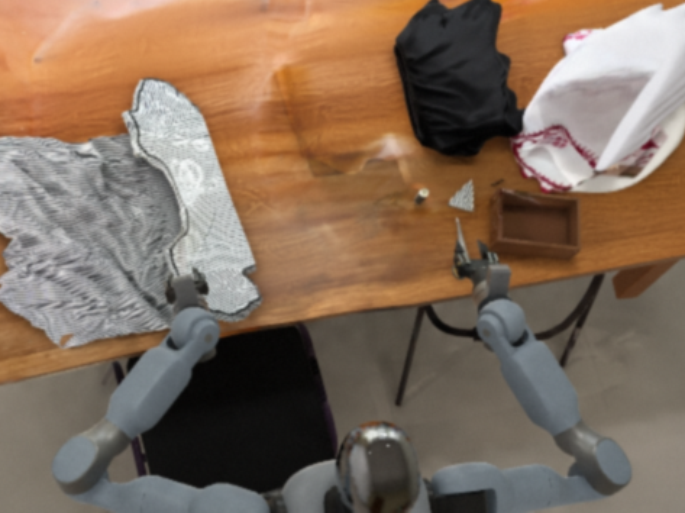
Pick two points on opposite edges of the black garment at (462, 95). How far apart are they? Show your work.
Physical size ≈ 38.9 cm
Opposite edges: (440, 3), (477, 153)
Size in pixels = √((477 - 440)² + (153 - 3)²) = 154 px
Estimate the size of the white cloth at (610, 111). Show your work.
Physical size ≈ 50.3 cm
Opposite edges: (568, 191), (664, 10)
Size in pixels = √((664 - 568)² + (191 - 10)²) = 205 px
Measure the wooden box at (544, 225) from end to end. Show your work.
Physical size ≈ 21.4 cm
Opposite edges: (489, 219), (580, 229)
Size in pixels = √((580 - 489)² + (229 - 219)²) = 92 px
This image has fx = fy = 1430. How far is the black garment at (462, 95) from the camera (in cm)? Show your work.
Depth = focal length · physical size / size in pixels = 1430 · 38.9 / 154 = 361.2 cm
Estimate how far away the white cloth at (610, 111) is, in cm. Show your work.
Depth = focal length · physical size / size in pixels = 1430 · 50.3 / 205 = 350.9 cm
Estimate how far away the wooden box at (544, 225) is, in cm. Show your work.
Depth = focal length · physical size / size in pixels = 1430 · 21.4 / 92 = 332.6 cm
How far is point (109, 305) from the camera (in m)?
3.202
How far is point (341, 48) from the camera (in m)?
3.551
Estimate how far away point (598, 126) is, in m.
3.407
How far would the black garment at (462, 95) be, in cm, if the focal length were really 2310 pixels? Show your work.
Depth = focal length · physical size / size in pixels = 2310 · 38.9 / 154 = 583.5 cm
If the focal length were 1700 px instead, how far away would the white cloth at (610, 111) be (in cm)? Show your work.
Depth = focal length · physical size / size in pixels = 1700 · 50.3 / 205 = 417.1 cm
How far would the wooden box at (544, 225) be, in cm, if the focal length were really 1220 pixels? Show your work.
Depth = focal length · physical size / size in pixels = 1220 · 21.4 / 92 = 283.8 cm
